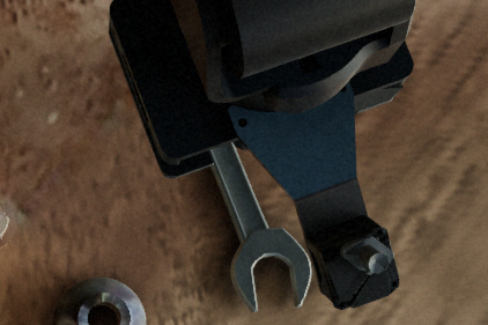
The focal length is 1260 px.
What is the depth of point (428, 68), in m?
0.668
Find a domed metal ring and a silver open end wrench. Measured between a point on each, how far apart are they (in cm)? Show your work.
Domed metal ring: at (72, 302), depth ~ 56.9 cm
Silver open end wrench: at (224, 157), depth ~ 61.4 cm
Gap across the image ~ 9.3 cm
Depth gap = 61.4 - 56.9 = 4.5 cm
Total distance = sqrt(gap across the image**2 + depth gap**2) = sqrt(9.3**2 + 4.5**2) = 10.3 cm
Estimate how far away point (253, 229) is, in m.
0.608
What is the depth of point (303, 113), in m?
0.466
